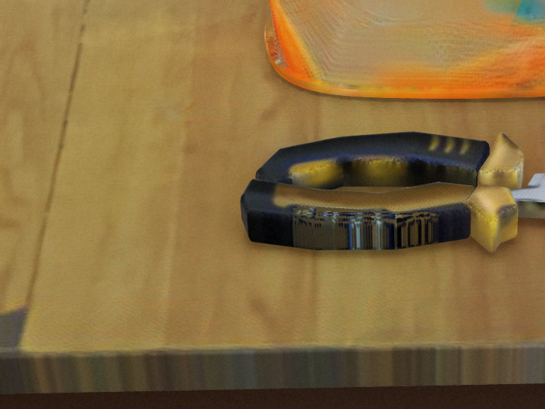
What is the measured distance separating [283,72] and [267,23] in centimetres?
3.8

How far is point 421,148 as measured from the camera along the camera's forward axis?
0.63 m

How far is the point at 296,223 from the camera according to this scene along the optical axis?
0.60 m

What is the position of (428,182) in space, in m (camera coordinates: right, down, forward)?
(0.059, -0.008, 0.631)

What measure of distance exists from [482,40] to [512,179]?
0.254 ft

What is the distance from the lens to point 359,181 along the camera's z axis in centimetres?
63.6

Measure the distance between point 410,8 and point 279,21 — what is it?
57 mm

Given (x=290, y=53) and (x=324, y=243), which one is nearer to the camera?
(x=324, y=243)

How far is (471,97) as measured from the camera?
680 mm

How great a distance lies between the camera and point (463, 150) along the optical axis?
24.79 inches

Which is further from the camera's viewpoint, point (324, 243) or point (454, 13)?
point (454, 13)

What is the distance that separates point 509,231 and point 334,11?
130 millimetres

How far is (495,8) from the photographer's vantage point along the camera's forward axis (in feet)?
2.18

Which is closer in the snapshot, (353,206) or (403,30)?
(353,206)

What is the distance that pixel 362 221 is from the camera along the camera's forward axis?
0.60 meters

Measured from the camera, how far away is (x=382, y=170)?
631 millimetres

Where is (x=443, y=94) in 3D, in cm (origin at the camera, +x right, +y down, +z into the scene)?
(7.0, -4.5, 68.0)

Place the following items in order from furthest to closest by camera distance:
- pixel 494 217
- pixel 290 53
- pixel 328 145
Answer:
pixel 290 53, pixel 328 145, pixel 494 217

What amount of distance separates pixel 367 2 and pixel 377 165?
7.9 centimetres

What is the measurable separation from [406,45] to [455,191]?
0.09 m

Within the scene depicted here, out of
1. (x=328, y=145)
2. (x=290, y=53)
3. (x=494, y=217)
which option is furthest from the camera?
(x=290, y=53)

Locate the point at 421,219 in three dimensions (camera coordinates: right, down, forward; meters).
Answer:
(0.054, 0.005, 0.601)

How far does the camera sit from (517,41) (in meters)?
0.67
